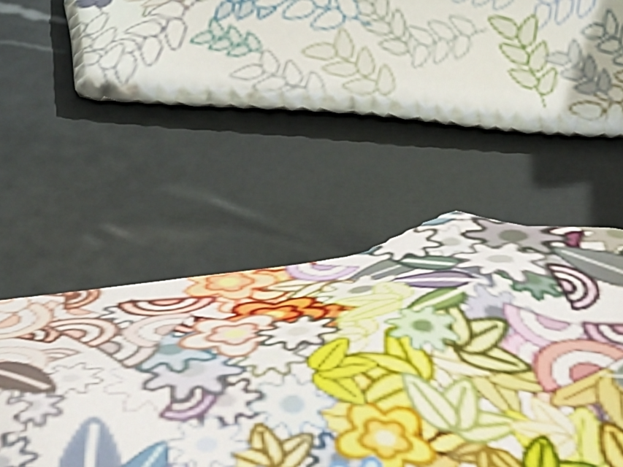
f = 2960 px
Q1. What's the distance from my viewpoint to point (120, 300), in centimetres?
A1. 82.0 cm or so.

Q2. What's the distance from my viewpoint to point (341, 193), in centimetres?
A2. 94.1 cm or so.

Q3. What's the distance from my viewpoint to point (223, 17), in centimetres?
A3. 97.8 cm or so.

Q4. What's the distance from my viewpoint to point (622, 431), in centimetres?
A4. 77.5 cm or so.

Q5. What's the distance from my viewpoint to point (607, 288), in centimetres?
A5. 82.3 cm or so.

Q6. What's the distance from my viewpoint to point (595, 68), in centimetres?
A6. 96.2 cm or so.

